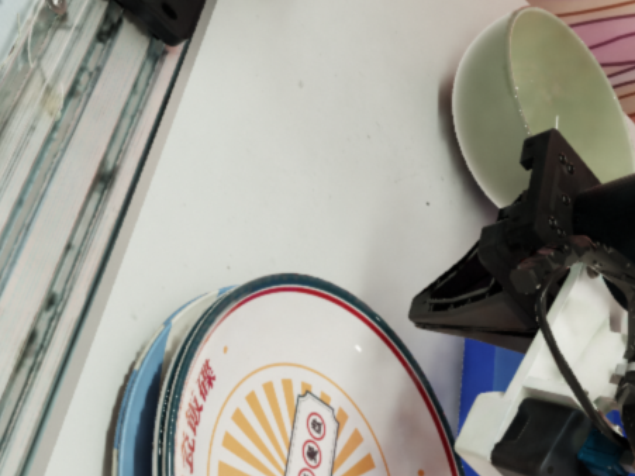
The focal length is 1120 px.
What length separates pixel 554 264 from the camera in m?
0.414

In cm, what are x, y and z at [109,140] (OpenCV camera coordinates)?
(-9.8, -4.6, 52.2)

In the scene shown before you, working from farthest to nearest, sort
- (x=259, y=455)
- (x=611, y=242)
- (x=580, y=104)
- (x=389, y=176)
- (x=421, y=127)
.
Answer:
(x=580, y=104) → (x=421, y=127) → (x=389, y=176) → (x=259, y=455) → (x=611, y=242)

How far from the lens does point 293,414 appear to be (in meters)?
0.521

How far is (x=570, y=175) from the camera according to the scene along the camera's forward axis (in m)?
0.481

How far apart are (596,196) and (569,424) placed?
0.330 ft

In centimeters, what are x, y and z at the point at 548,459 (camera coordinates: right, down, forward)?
(7.9, 7.7, 41.1)

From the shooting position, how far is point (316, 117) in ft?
2.134

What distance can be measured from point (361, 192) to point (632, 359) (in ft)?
0.844

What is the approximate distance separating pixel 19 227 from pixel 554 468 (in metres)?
0.234

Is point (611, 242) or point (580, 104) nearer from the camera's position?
point (611, 242)

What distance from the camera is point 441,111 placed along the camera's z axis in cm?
76.5

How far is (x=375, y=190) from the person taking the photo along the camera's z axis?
67.3cm

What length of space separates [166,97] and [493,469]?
0.255 metres

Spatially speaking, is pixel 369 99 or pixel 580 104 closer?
pixel 369 99

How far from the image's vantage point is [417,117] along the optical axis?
29.06 inches

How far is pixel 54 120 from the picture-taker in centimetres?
49.9
